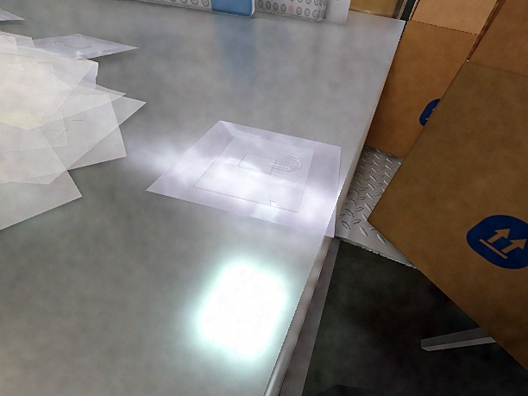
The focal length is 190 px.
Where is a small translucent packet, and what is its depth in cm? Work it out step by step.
Position in the image: (291, 169)
Edge pixels: (183, 153), (337, 192)
Span in the image = sqrt((337 - 183)^2 + (192 - 153)^2) = 159 px
Physical span ≈ 6.5 cm
Depth = focal length * physical span / span in the image = 190 * 6.5 / 159 = 7.8 cm
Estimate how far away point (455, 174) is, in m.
0.284
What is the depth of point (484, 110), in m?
0.237
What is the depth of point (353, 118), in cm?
13.1
